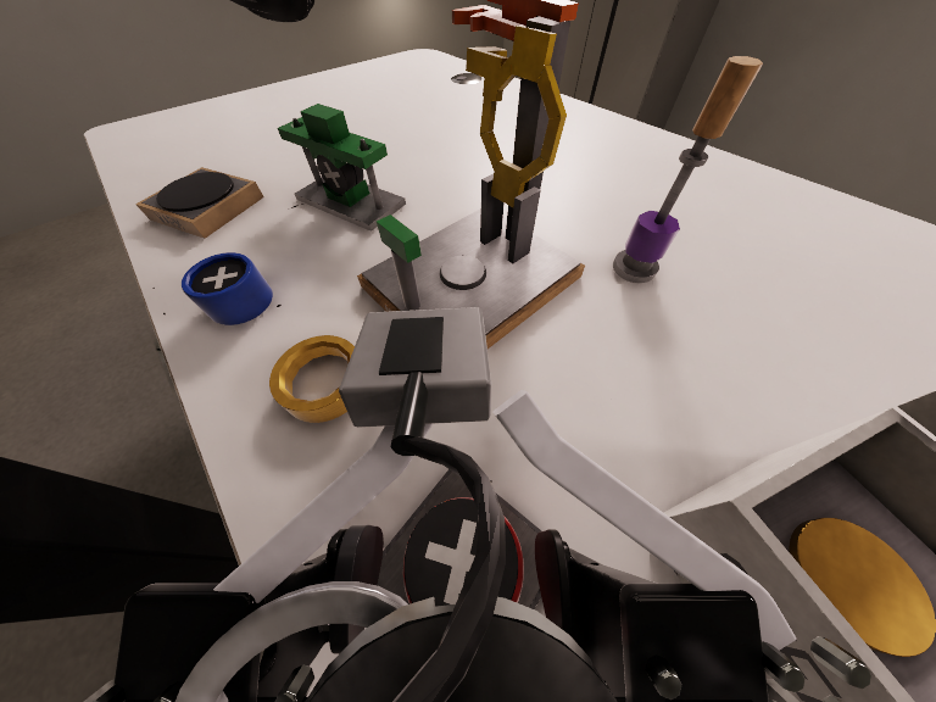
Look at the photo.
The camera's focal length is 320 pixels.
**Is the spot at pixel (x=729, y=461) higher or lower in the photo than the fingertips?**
The spot at pixel (x=729, y=461) is higher in the photo.

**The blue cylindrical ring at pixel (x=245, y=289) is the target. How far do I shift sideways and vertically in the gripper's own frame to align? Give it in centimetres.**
In the gripper's own frame, pointing the fingers straight at the blue cylindrical ring at pixel (x=245, y=289) calls for a shift of 20.1cm left and 17.6cm up.

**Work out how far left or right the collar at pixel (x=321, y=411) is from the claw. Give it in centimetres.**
Roughly 10.6cm left for the collar at pixel (x=321, y=411).

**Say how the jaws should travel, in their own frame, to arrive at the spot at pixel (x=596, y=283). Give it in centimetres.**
In the end effector's frame, the offset from the fingertips to the spot at pixel (x=596, y=283) is 14.4cm right, 19.8cm up and 15.2cm forward.

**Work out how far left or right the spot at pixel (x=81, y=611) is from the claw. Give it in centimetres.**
Roughly 27.5cm left for the spot at pixel (x=81, y=611).

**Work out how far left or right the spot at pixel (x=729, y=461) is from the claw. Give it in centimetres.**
Roughly 19.9cm right for the spot at pixel (x=729, y=461).

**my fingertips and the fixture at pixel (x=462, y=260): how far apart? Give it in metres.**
That's about 0.254m.

